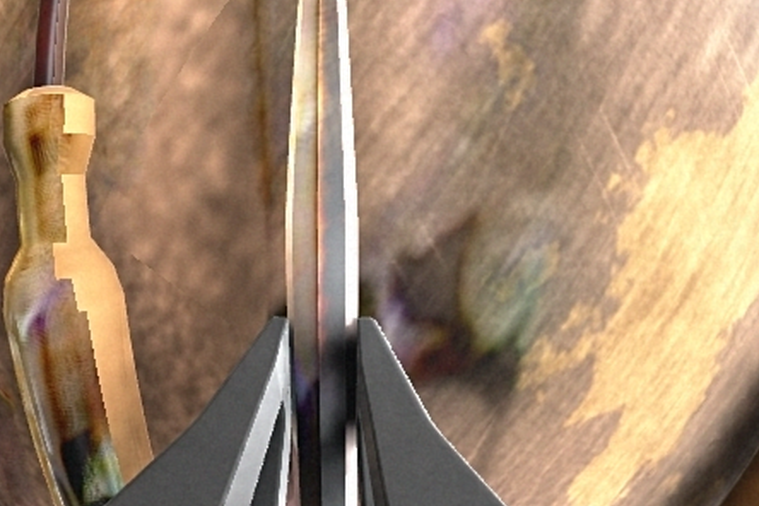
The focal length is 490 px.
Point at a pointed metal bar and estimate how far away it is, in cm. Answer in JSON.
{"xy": [317, 231], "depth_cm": 8.1}
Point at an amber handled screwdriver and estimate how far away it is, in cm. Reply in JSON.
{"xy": [52, 127], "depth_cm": 8.0}
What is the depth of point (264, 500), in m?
0.07
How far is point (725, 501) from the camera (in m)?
0.11
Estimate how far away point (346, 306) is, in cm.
8.4
